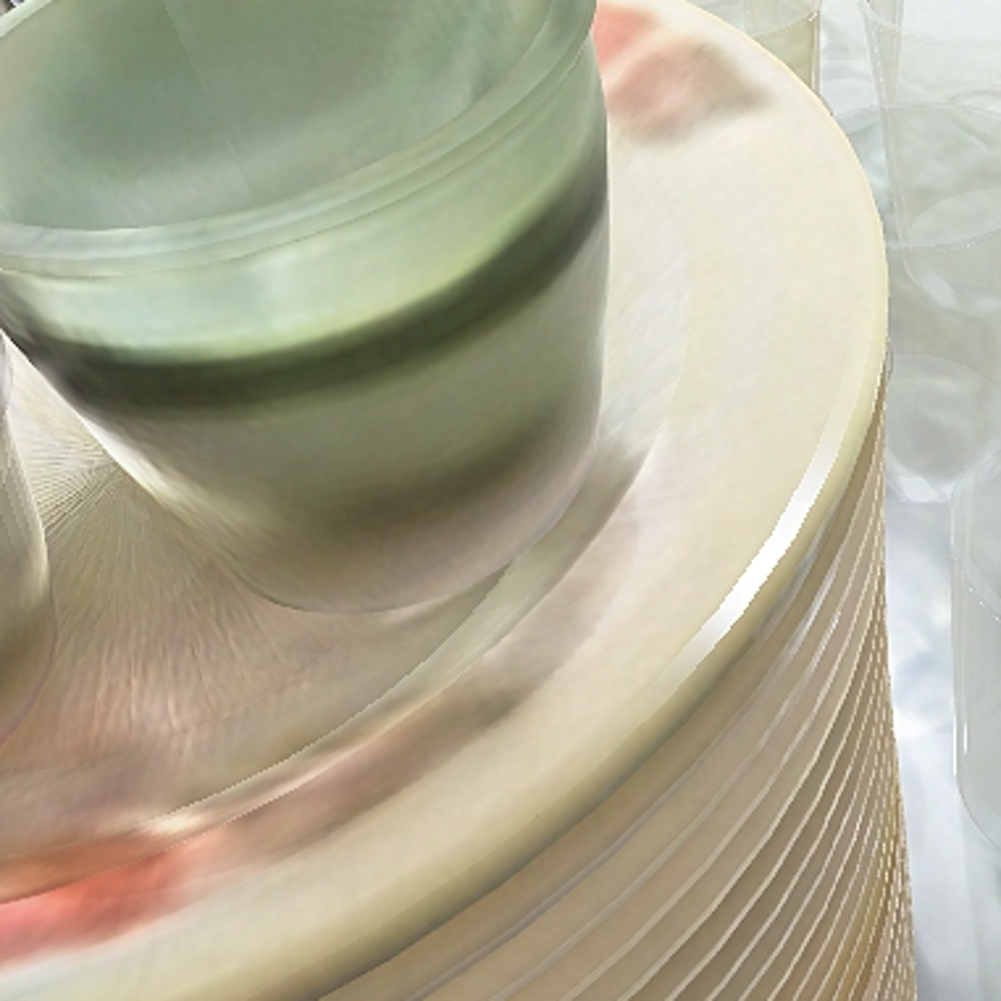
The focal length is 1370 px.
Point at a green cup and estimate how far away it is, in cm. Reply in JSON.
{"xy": [235, 101], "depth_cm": 16.1}
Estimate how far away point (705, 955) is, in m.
0.134
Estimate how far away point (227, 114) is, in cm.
16.2
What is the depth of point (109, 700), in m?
0.155
